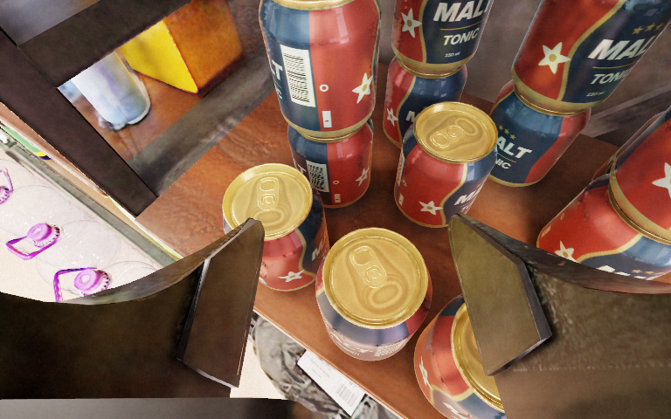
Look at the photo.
Guess how far the spot at column 562, row 369 is from the lens. (in centimetres) Reply in plain English.
The picture puts the spot at column 562, row 369 at a depth of 7.8cm.
Compare the spot at column 551, row 393 with the spot at column 133, row 14: which one is closer to the camera? Reply in plain English.
Of the spot at column 133, row 14 and the spot at column 551, row 393, the one nearer the lens is the spot at column 551, row 393.
Who's farther from the camera here, the spot at column 382, row 115 or the red blue can located at column 451, row 147? Reply in plain English.
Of the spot at column 382, row 115 and the red blue can located at column 451, row 147, the one farther from the camera is the spot at column 382, row 115.
I want to know how far the spot at column 199, row 285 is from the camera. (in centimetres) Reply in plain English.
The camera depth at the spot at column 199, row 285 is 9.6cm.
How distant is the spot at column 199, row 285 from the spot at column 133, row 14? (in centimetres) Reply in plain English.
Between the spot at column 133, row 14 and the spot at column 199, row 285, the distance is 22.5cm.
How far off is the spot at column 511, row 208 from whoever took this picture? (in centimetres) Reply in plain English.
The camera sees the spot at column 511, row 208 at a depth of 29.1cm.
How far is the spot at column 551, row 393 away from the red blue can located at column 451, row 147? (in centimetres) Reply in plain English.
A string stretched from the spot at column 551, row 393 to the red blue can located at column 451, row 147 would measure 16.0cm.
dist the spot at column 210, row 35 to the spot at column 562, row 369? (in centimetres) Reply in plain English.
distance from the spot at column 210, row 35 to the spot at column 562, row 369 is roughly 41.4cm
